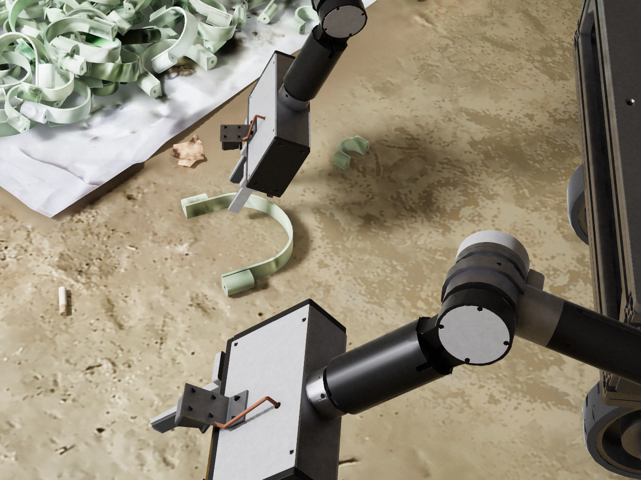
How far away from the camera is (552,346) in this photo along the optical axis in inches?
35.90

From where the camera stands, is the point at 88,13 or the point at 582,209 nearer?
the point at 582,209

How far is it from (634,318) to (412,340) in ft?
0.993

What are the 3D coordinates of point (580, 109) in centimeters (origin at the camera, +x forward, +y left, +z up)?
(146.0, -27.8, 14.0)

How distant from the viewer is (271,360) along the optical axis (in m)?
0.985

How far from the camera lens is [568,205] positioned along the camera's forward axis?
1.600 m

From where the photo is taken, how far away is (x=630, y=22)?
136.1 centimetres

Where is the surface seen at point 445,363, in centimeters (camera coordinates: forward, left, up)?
(90.4, -8.3, -8.2)

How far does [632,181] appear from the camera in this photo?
1210 millimetres

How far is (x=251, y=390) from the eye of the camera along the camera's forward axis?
979 millimetres

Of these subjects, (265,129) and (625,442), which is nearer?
(625,442)

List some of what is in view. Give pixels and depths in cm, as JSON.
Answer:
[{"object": "green clip", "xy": [41, 61], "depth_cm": 173.9}]

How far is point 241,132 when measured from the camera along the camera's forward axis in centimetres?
159.7

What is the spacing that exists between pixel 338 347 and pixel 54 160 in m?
0.821

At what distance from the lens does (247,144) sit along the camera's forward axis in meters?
1.601

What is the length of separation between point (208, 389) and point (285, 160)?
531 mm

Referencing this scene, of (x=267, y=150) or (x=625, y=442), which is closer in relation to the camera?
(x=625, y=442)
